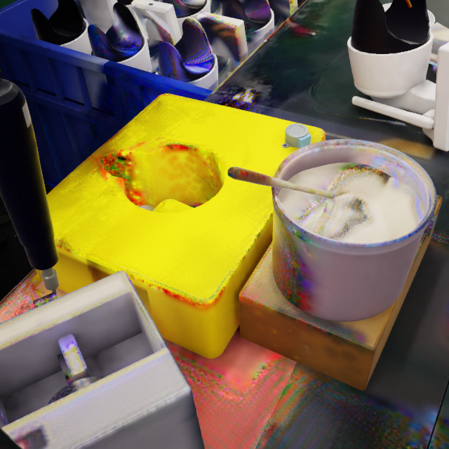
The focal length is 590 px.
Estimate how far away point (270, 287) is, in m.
0.531
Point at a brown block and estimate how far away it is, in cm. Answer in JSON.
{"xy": [259, 298], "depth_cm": 52.2}
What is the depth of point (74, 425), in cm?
36.1
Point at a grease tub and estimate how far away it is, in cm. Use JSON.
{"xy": [327, 259], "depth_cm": 44.7}
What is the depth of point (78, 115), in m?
1.204
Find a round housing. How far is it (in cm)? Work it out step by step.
Pixel: (402, 53)
Opposite edges: (347, 45), (431, 45)
Size in the image = 431 - 347 = 84 px
Actual size ≈ 10.9 cm
Depth = focal length × actual size / size in the image = 590 × 10.9 / 84 = 76.6 cm
